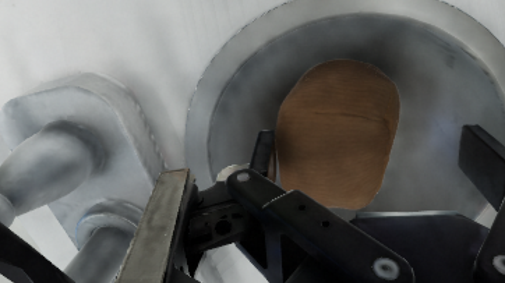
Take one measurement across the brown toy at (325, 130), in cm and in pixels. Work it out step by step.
Physical span ≈ 5.5 cm
Opposite edges: (277, 118), (393, 147)
Span in pixels = √((393 - 277)² + (147 - 118)²) = 120 px
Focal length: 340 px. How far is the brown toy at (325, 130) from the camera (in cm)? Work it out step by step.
Depth = focal length · physical span / span in pixels = 340 · 5.5 / 120 = 15.6 cm
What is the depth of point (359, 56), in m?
0.201
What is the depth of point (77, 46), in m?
0.150
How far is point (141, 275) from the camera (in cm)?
7.2
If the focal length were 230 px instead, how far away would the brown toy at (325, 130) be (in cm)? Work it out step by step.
Depth = focal length · physical span / span in pixels = 230 · 5.5 / 120 = 10.5 cm
